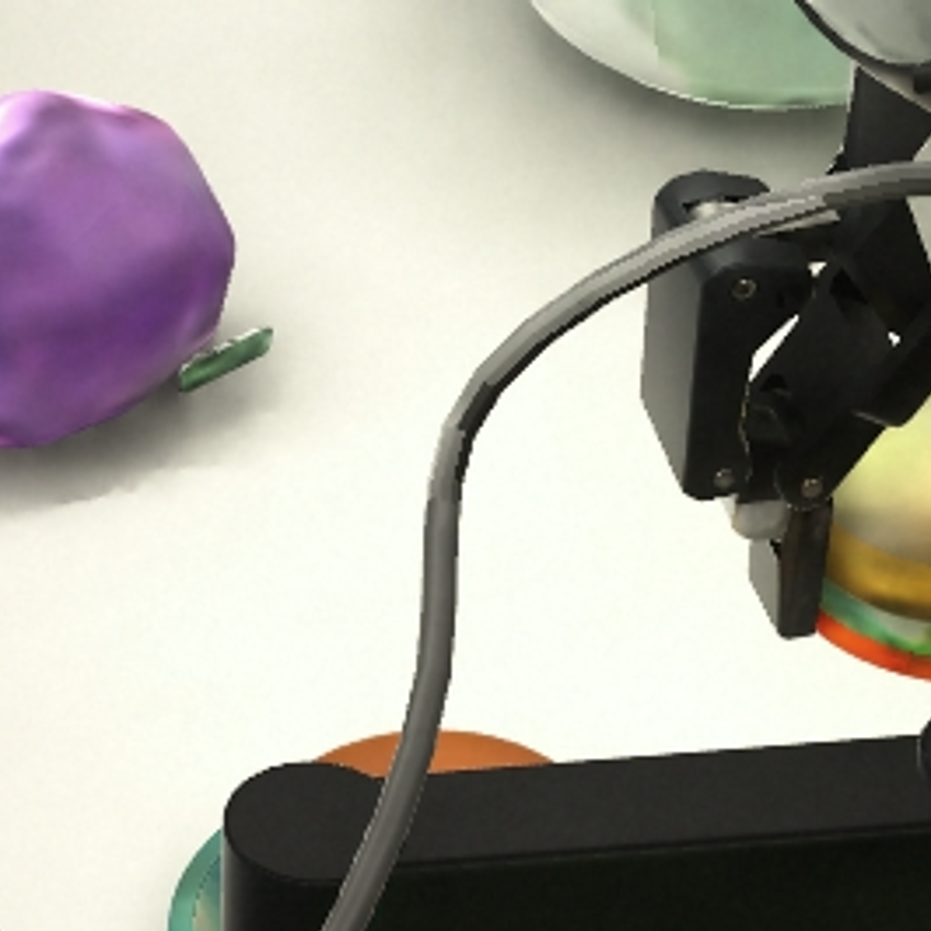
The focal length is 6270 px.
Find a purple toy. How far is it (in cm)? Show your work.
Location: (120, 281)
Endpoints: (122, 105), (122, 416)
Size in pixels = 416 - 105 = 311 px
Actual size: about 6.5 cm
Depth = focal length * actual size / size in pixels = 6270 * 6.5 / 311 = 131.0 cm
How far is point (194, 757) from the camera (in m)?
1.25
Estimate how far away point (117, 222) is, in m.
1.30
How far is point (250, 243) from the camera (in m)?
1.38
